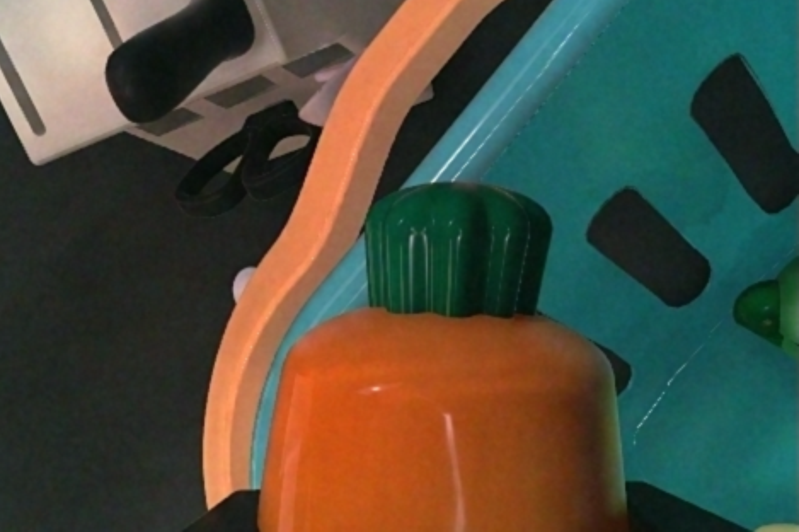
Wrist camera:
(1) Does the direction the gripper faces take it within 1.5 cm of the black scissors?
Solution: no
(2) Does the direction the gripper faces take it within 3.2 cm of the knife at (160, 57)?
Solution: no
(3) Determine if the end effector, advanced 41 cm along its pointing direction, would still be short of the black scissors.
Solution: no
(4) how far ahead of the gripper tips is the knife at (160, 57) along its axis
Reply in plain English.
Solution: The forward distance from the fingertips along the gripper's pointing direction to the knife at (160, 57) is 7.7 cm.
